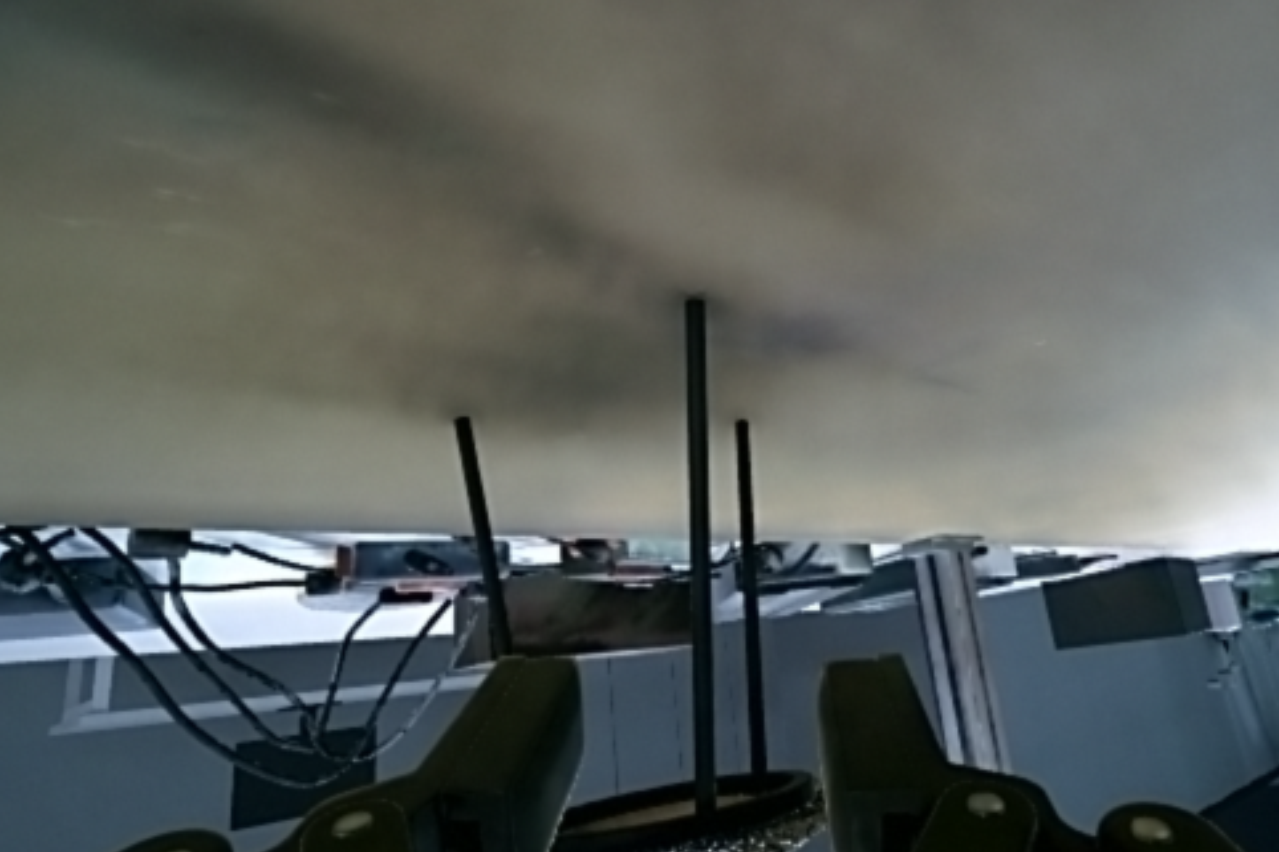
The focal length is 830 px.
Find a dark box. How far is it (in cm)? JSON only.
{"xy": [1176, 609], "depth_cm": 147.1}
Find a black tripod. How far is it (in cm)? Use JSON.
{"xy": [595, 842], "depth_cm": 19.6}
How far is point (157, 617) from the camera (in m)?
0.394
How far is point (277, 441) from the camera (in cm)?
28.2
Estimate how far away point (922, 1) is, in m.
0.127
